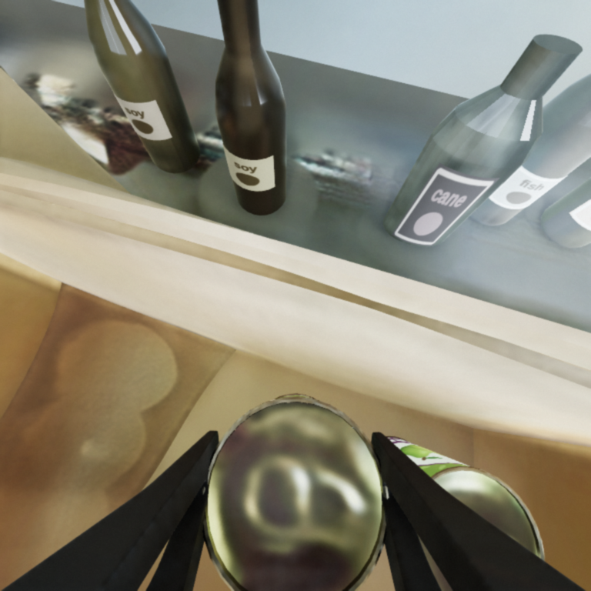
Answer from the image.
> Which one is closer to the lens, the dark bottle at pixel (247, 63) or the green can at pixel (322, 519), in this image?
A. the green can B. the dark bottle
A.
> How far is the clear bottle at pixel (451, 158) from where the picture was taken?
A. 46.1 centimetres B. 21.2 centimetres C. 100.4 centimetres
B.
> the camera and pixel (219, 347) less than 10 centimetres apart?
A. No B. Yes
A.
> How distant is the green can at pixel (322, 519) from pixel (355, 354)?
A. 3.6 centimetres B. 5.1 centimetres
B.
